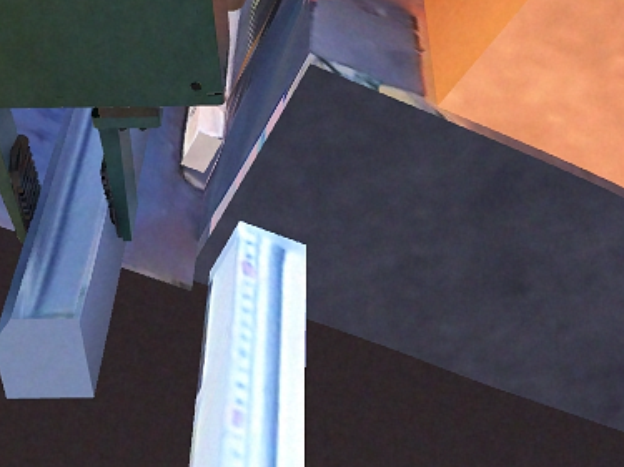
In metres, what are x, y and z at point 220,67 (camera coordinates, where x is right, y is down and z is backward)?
(-0.035, -0.064, -0.444)

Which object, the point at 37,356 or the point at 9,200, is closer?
the point at 37,356

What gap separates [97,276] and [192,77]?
10.1cm

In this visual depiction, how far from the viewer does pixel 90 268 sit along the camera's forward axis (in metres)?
0.480

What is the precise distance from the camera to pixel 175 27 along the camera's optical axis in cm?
42.9

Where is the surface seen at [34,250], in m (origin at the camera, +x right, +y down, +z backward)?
(-0.115, 0.007, -0.489)

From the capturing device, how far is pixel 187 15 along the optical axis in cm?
42.5

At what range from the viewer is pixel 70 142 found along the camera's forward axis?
0.550 m

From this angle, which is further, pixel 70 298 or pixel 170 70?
pixel 70 298

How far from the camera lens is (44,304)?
476 mm

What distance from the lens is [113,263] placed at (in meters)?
0.530

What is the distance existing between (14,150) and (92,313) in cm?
8.1

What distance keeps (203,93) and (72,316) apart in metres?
0.104

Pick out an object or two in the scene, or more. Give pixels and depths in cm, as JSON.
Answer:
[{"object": "long profile bar", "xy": [60, 251], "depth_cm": 50.0}]

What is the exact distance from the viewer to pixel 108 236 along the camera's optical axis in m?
0.518

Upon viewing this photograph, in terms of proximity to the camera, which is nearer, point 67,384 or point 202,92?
point 202,92

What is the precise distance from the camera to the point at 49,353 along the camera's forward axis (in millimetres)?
471

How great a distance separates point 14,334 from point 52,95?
0.312ft
